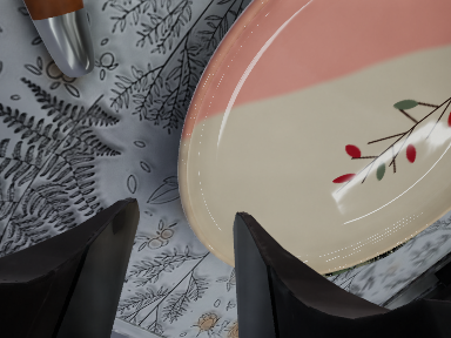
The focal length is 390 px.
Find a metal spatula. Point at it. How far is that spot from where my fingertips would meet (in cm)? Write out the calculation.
Where the fingertips would meet: at (185, 200), depth ≈ 14.2 cm
Metal spatula: at (55, 19), depth ≈ 16.0 cm
Forward = object depth - fingertip depth = 16.0 - 14.2 = 1.8 cm
Right of the fingertips ≈ -5.5 cm
Down from the fingertips ≈ -7.4 cm
Straight-line distance = √(forward² + right² + down²) = √(1.8² + (-5.5)² + (-7.4)²) = 9.4 cm
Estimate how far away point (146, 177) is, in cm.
22.9
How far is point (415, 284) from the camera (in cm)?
37.5
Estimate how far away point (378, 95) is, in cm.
19.7
